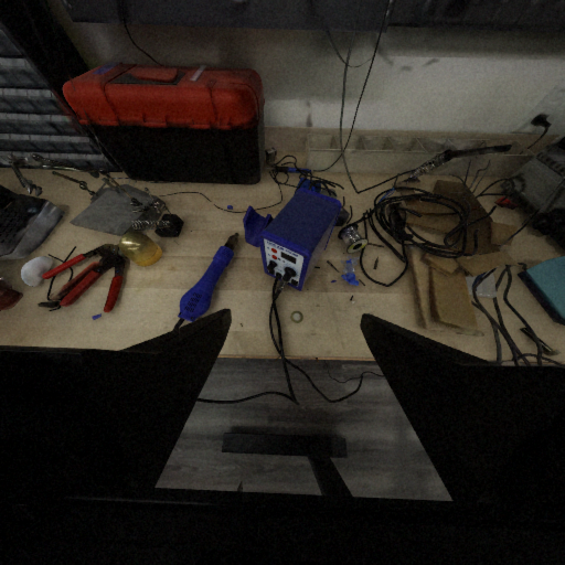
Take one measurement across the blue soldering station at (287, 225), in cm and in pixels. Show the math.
Physical size ≈ 19.3 cm
Edges: (264, 272), (306, 188)
Size in the image = √((306 - 264)² + (272 - 188)²) = 94 px
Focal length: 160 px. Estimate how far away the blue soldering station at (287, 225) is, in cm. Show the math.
Depth = focal length × physical size / size in the image = 160 × 19.3 / 94 = 32.9 cm
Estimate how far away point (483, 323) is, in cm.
35.1
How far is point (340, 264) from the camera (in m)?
0.416
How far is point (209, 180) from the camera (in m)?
0.546
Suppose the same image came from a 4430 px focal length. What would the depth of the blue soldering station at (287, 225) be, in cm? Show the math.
Depth = focal length × physical size / size in the image = 4430 × 19.3 / 94 = 909.6 cm
